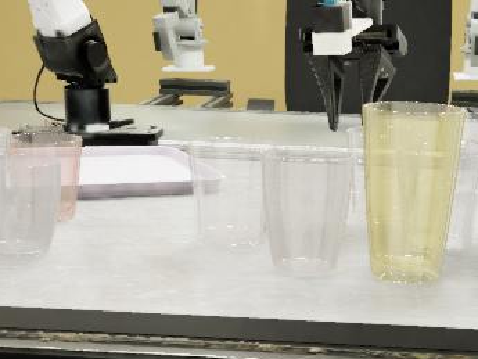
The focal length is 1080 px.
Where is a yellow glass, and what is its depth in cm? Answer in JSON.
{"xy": [424, 194], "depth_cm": 85.5}
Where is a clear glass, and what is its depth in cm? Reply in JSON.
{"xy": [294, 229], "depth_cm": 87.2}
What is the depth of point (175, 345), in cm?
76.3
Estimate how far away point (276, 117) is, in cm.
191.3
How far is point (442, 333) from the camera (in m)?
0.769
